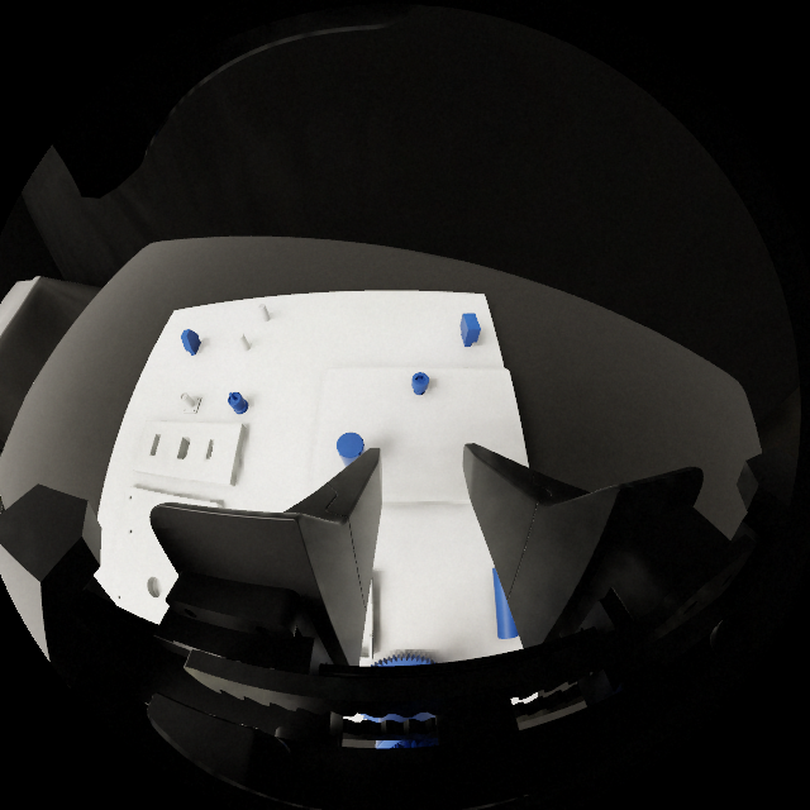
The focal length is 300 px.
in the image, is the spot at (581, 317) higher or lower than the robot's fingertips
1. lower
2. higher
2. higher

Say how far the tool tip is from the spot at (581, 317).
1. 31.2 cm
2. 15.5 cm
1. 31.2 cm

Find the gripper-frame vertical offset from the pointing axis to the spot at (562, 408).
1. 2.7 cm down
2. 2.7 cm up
1. 2.7 cm down

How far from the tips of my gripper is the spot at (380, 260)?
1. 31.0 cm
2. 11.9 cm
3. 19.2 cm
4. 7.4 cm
1. 31.0 cm

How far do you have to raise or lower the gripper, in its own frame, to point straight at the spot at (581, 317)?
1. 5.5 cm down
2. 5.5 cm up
2. 5.5 cm up

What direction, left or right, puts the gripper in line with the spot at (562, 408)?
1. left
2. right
2. right

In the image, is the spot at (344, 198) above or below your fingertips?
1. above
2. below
1. above

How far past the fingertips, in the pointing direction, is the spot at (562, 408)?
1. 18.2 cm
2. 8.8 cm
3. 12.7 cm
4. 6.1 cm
3. 12.7 cm

